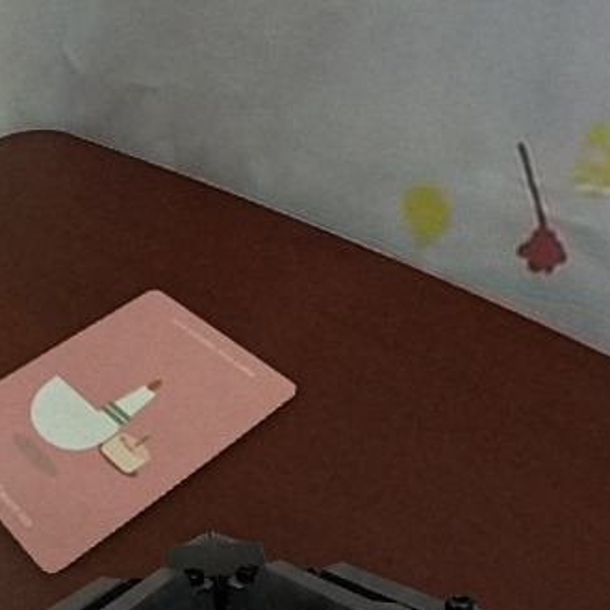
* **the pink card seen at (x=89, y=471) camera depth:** 27.4cm
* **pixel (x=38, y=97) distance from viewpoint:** 48.6cm
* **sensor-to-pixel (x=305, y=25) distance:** 34.6cm
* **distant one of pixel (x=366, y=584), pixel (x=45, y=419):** pixel (x=45, y=419)
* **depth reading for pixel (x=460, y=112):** 32.9cm
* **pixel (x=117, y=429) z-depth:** 29.2cm
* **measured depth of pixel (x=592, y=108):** 29.2cm
